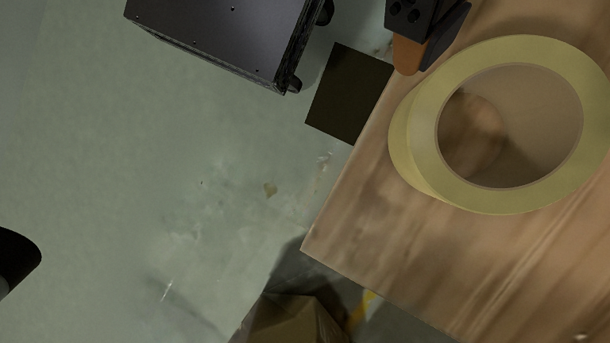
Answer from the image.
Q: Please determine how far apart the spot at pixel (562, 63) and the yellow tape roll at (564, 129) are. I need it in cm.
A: 4.0 centimetres
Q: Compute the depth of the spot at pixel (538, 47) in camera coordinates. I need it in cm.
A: 10.7 centimetres
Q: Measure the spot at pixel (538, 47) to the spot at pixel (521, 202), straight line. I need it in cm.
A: 9.5 centimetres
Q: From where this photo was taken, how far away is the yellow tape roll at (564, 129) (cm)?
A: 11.4 centimetres
